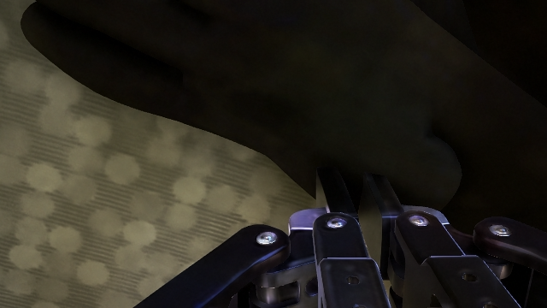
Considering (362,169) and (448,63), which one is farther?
(362,169)

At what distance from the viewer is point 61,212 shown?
22.1 cm

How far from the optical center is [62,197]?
0.219 meters

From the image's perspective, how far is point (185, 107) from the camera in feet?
0.551

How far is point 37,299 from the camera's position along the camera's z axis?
0.236m

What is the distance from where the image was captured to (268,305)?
0.124m

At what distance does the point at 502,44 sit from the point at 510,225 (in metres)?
0.088

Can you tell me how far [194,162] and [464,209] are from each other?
110 mm

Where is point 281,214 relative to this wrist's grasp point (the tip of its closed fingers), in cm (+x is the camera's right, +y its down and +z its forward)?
(-2.2, 1.5, 5.3)

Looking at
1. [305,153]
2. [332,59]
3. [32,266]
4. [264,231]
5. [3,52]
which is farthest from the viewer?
[32,266]

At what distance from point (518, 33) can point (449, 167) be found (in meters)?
0.066

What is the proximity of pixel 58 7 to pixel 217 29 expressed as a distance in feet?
0.169

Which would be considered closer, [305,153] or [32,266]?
[305,153]

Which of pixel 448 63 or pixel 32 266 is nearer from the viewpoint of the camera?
pixel 448 63

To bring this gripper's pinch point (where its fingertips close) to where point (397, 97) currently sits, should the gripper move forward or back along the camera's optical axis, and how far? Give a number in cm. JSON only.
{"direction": "back", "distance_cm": 2.5}

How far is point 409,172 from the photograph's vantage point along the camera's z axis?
0.514 feet

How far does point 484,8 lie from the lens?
178mm

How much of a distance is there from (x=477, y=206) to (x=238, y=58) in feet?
0.304

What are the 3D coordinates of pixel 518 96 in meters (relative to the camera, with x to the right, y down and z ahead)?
(0.071, -0.017, 0.145)

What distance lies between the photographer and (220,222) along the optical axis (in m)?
0.227

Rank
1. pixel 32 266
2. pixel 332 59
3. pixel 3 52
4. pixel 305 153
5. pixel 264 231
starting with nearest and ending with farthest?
pixel 264 231 → pixel 332 59 → pixel 305 153 → pixel 3 52 → pixel 32 266

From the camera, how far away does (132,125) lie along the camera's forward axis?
0.209 m

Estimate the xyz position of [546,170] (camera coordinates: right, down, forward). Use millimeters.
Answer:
(82, 5, 151)

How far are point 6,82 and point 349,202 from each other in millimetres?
147

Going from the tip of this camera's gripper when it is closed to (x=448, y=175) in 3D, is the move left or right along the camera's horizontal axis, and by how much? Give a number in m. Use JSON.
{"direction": "right", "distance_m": 0.028}

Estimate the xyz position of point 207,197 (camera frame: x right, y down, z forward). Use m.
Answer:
(-0.029, 0.019, 0.222)

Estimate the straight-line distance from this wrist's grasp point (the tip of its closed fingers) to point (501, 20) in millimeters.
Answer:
82
